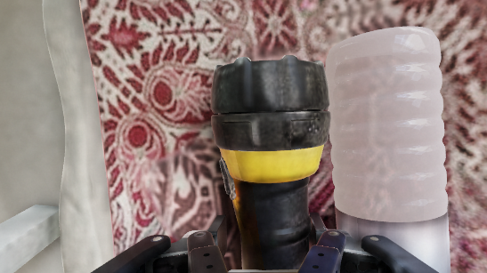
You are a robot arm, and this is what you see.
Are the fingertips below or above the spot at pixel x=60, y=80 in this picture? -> below
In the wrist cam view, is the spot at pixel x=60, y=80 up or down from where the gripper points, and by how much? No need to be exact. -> 10 cm up
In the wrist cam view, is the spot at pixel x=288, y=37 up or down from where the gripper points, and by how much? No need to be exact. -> 13 cm up
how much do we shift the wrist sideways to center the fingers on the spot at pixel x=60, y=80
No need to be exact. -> 16 cm left
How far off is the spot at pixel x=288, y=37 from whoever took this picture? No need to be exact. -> 17 cm
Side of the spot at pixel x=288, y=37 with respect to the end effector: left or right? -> right
